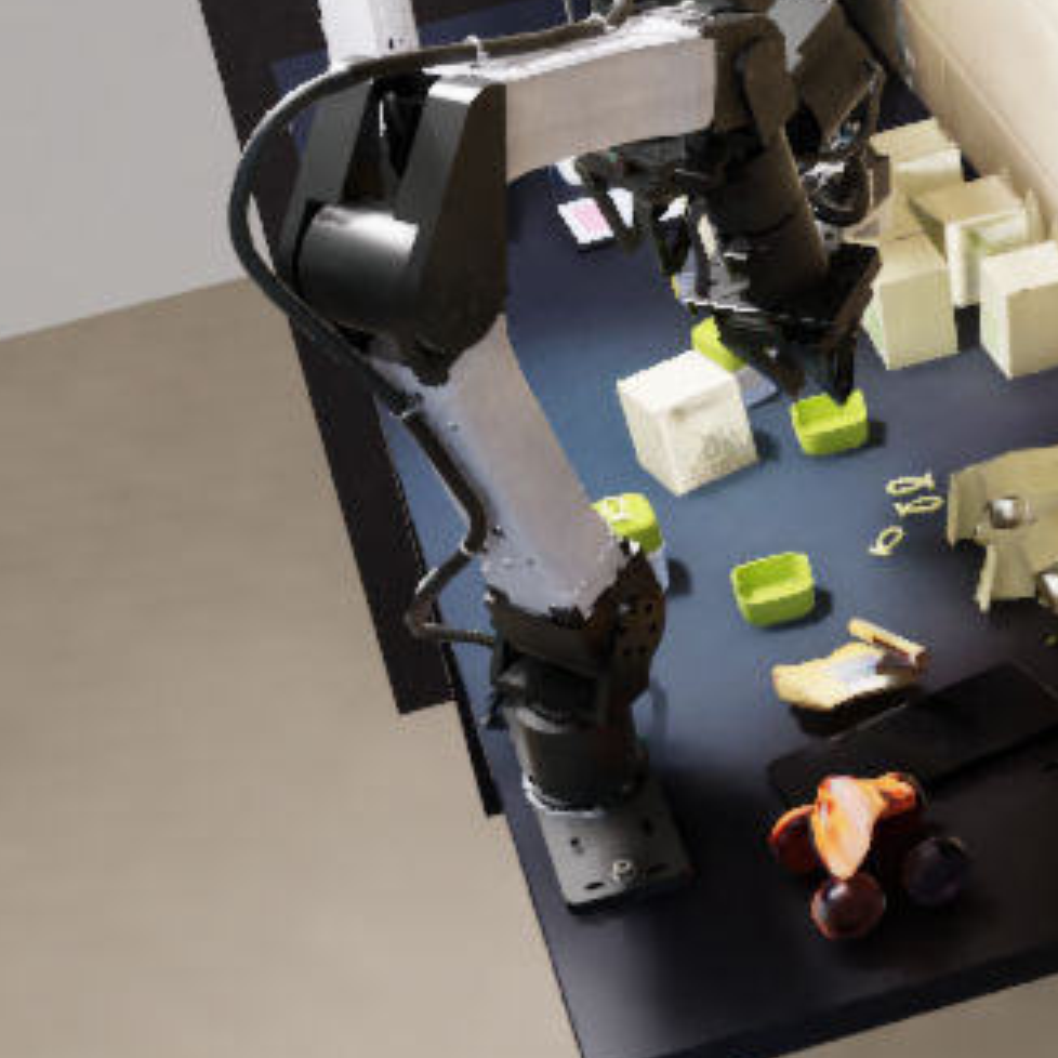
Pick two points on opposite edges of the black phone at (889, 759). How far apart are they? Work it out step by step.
True size ≈ 16.7 cm
Endpoints: (785, 804), (1051, 691)
Size in pixels = √((1051 - 785)² + (804 - 691)²) = 289 px
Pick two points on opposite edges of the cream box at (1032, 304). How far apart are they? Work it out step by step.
True size ≈ 8.4 cm
Endpoints: (1032, 246), (1032, 373)
Size in pixels = 373 - 246 = 127 px
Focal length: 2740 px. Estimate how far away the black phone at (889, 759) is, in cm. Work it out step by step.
Distance = focal length · true size / size in pixels = 2740 · 16.7 / 289 = 158.3 cm
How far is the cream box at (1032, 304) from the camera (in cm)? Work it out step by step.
Distance = focal length · true size / size in pixels = 2740 · 8.4 / 127 = 181.2 cm
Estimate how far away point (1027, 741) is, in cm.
151.5
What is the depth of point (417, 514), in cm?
179.9
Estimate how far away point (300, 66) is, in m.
2.392
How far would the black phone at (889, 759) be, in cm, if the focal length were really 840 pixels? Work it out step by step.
Distance = focal length · true size / size in pixels = 840 · 16.7 / 289 = 48.5 cm
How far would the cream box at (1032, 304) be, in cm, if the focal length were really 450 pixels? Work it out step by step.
Distance = focal length · true size / size in pixels = 450 · 8.4 / 127 = 29.8 cm
